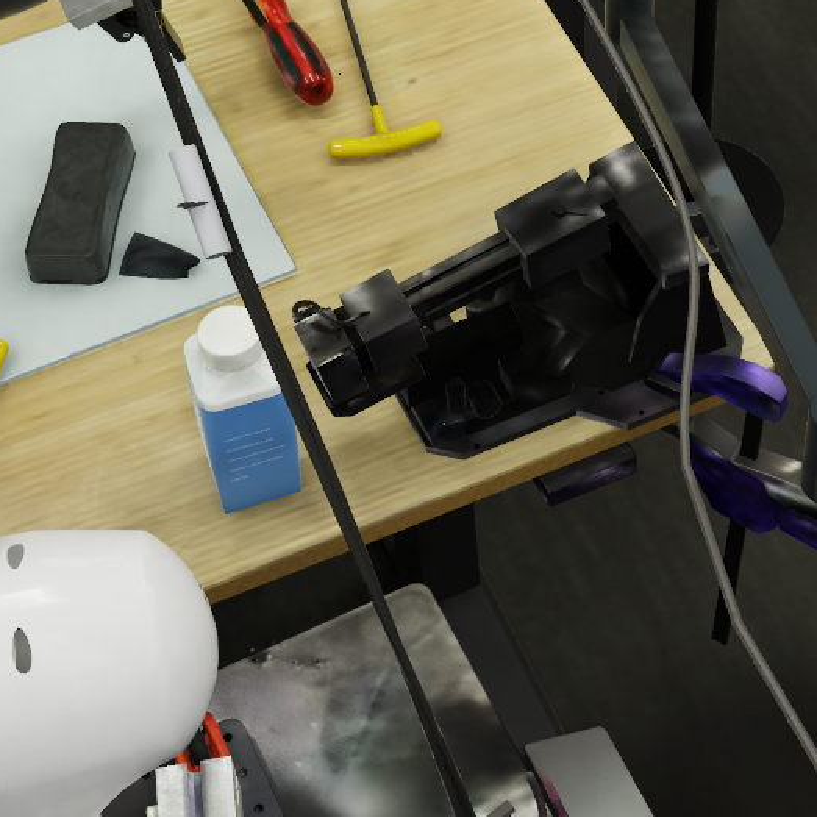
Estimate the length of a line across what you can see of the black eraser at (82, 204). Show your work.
Actual span: about 5.5 cm
Edge pixels: (42, 195), (120, 213)
Apparent span = sqrt((120 - 42)^2 + (213 - 195)^2) = 80 px
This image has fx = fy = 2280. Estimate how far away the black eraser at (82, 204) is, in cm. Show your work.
Depth = focal length * actual span / apparent span = 2280 * 5.5 / 80 = 156.8 cm
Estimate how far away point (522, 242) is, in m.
1.39
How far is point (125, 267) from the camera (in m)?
1.55
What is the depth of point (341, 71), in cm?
168.6
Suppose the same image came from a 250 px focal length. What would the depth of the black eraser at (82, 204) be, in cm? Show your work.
Depth = focal length * actual span / apparent span = 250 * 5.5 / 80 = 17.2 cm
